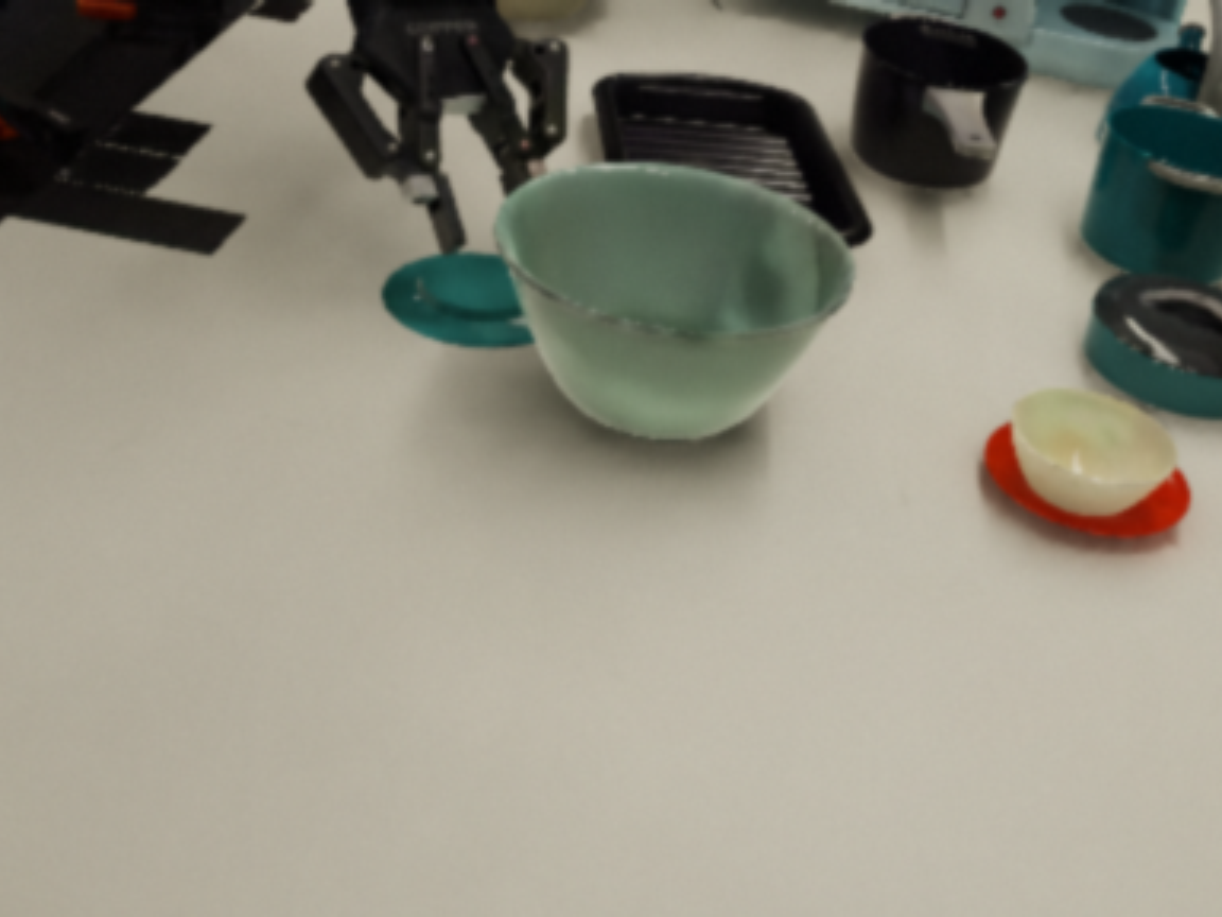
- Would the black saucepan @ (905, 109) go between two walls 20 centimeters apart? Write 1 for yes and 0 for no.
- 1
- How far is the teal pot @ (1198, 186) from me, looking through this camera?
- About 88.9 centimeters.
- Any idea how far the teal frying pan @ (1140, 370) is from the cream yellow bowl @ (1093, 456)?
- About 9.2 centimeters.
